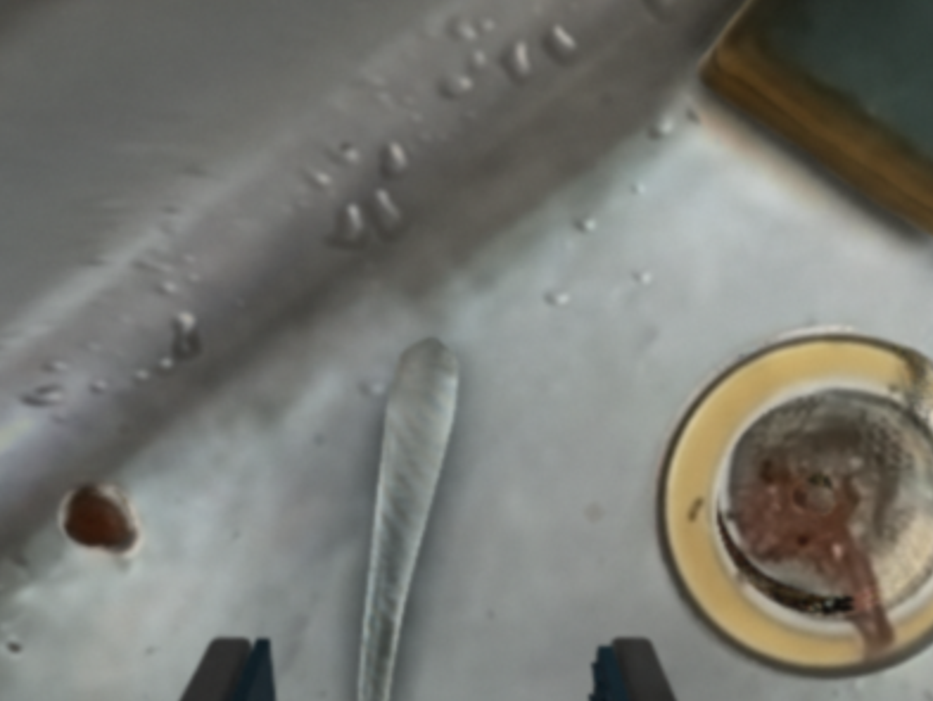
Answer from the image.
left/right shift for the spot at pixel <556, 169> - right: 30 mm
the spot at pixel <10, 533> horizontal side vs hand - left
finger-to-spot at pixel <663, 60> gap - 163 mm
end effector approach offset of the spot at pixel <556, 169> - 107 mm
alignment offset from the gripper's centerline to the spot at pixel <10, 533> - left: 111 mm, down: 15 mm
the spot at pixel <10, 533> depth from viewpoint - 188 mm
